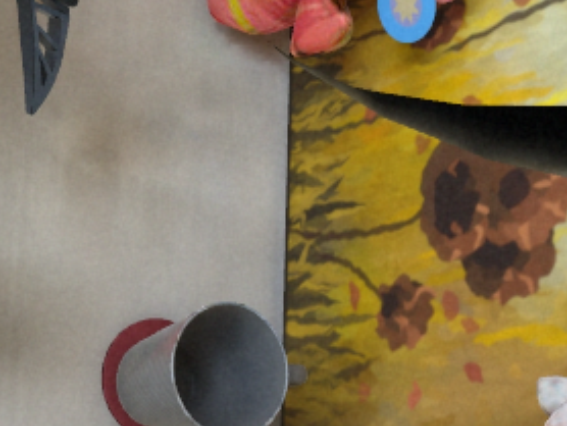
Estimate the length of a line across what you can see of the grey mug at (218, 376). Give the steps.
True size ≈ 11.7 cm
Endpoints: (136, 421), (281, 342)
Size in the image = √((281 - 136)² + (421 - 342)²) = 165 px
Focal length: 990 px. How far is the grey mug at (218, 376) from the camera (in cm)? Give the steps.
Depth = focal length × true size / size in the image = 990 × 11.7 / 165 = 70.2 cm
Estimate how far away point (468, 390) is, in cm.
65.0
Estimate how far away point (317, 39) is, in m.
0.72
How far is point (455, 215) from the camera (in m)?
0.68
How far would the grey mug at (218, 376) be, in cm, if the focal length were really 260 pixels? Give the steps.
Depth = focal length × true size / size in the image = 260 × 11.7 / 165 = 18.4 cm
